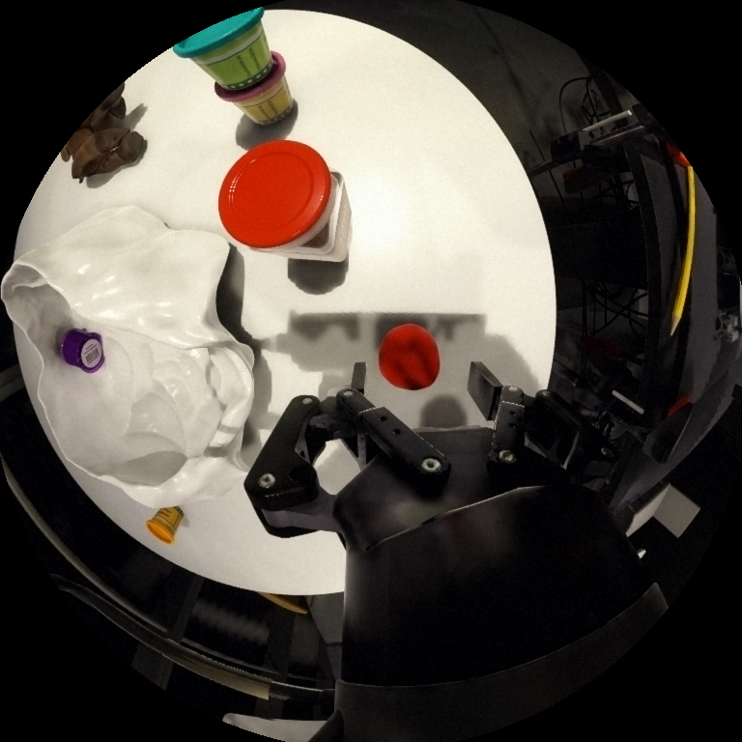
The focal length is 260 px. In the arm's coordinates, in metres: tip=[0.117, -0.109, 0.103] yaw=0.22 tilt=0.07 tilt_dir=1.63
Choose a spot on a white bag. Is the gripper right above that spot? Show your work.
White bag: pixel (139, 424)
Going straight down, the gripper lands at: (409, 353)
Gap right in the picture: about -0.299 m
Gap up in the picture: about -0.071 m
Picture right, in the arm's axes = (cos(yaw), sin(yaw)) = (cos(0.22), sin(0.22)) = (0.976, 0.218)
Picture up, in the arm's axes = (-sin(yaw), cos(yaw)) = (-0.218, 0.976)
Move = gap right * picture right + gap up * picture up = -0.299 * (0.976, 0.218) + (-0.071) * (-0.218, 0.976) = (-0.276, -0.134) m
Target = tip + move = (0.117, -0.109) + (-0.276, -0.134) = (-0.159, -0.243) m
Distance to move = sqrt((-0.276)^2 + (-0.134)^2) = 0.307 m
Lined up (within 0.02 m)? 0.307 >= 0.02, so no
